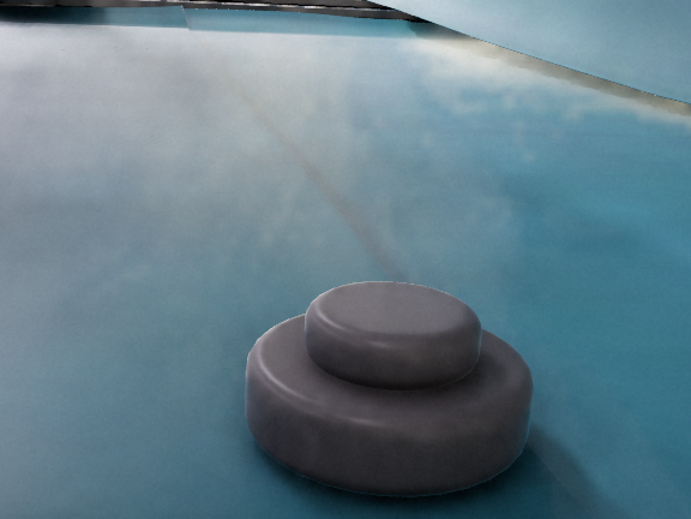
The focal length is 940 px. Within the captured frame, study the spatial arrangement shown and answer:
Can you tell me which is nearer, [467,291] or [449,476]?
[449,476]

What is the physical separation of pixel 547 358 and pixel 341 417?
68 millimetres

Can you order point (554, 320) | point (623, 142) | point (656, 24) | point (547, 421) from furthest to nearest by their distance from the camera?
1. point (656, 24)
2. point (623, 142)
3. point (554, 320)
4. point (547, 421)

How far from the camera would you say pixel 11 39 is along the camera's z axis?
2.161 ft

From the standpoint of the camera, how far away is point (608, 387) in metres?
0.173

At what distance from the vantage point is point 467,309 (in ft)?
0.484

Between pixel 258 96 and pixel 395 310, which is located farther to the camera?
pixel 258 96

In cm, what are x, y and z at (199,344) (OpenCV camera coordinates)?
(-2.8, 1.6, 18.1)

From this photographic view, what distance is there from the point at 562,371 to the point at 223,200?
0.136 meters

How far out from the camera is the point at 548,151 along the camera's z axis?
383mm

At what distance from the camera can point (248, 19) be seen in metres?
0.843

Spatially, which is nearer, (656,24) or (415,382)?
(415,382)

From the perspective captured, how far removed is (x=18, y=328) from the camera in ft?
0.601

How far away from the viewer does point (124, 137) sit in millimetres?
361

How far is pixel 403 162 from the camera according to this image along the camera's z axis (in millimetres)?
348

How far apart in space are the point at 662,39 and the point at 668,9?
0.017 m

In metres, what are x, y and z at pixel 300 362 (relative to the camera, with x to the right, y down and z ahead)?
(-0.007, 0.016, 0.144)

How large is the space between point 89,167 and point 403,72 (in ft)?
1.086

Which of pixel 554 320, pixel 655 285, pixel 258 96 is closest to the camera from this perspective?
pixel 554 320

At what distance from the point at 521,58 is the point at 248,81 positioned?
288 mm

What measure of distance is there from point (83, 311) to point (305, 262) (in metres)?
0.059

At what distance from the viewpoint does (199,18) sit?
0.831 metres

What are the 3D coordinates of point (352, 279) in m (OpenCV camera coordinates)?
(0.002, 0.005, 0.221)
